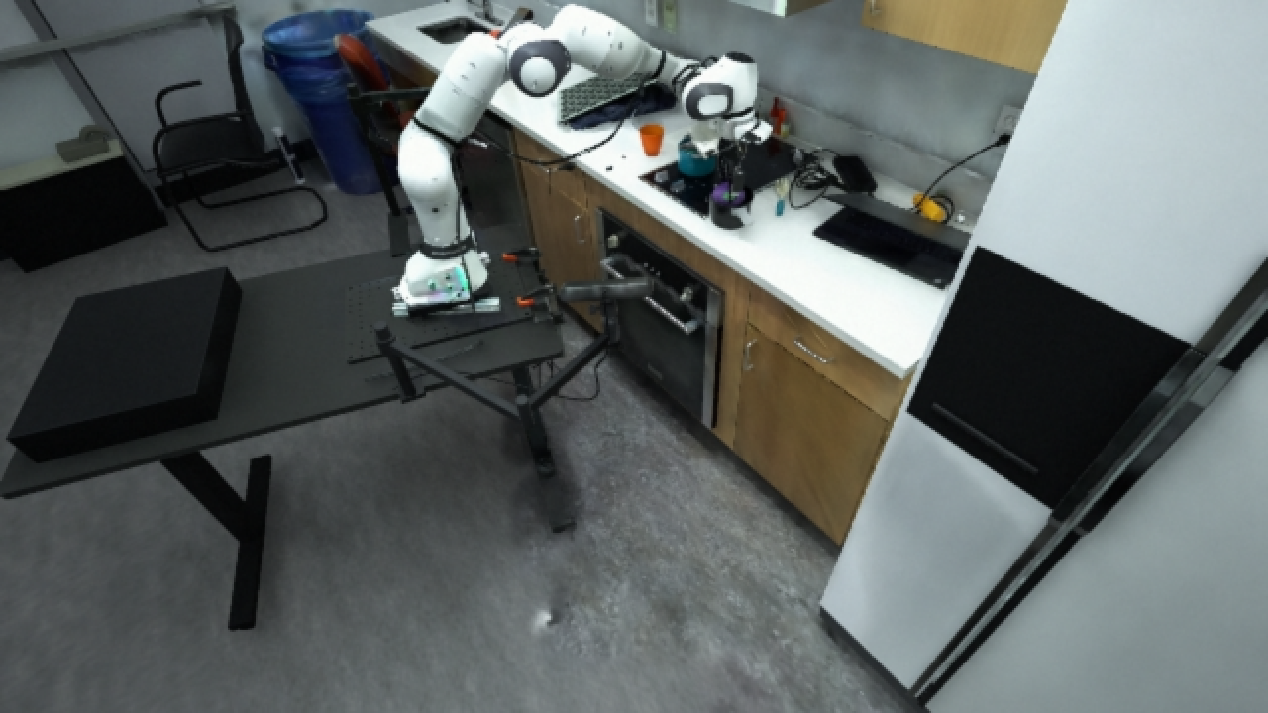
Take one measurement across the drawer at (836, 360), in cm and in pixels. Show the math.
Actual span: about 45.2 cm
Opposite edges: (749, 308), (901, 399)
Span in pixels = sqrt((901 - 749)^2 + (399 - 308)^2) = 177 px
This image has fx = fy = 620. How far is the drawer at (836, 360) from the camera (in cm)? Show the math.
Distance from the camera = focal length * actual span / span in pixels = 620 * 45.2 / 177 = 158.3 cm
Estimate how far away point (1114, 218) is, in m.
0.72
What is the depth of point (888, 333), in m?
1.36
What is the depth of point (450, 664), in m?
1.76
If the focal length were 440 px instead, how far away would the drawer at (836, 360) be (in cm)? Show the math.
Distance from the camera = focal length * actual span / span in pixels = 440 * 45.2 / 177 = 112.4 cm
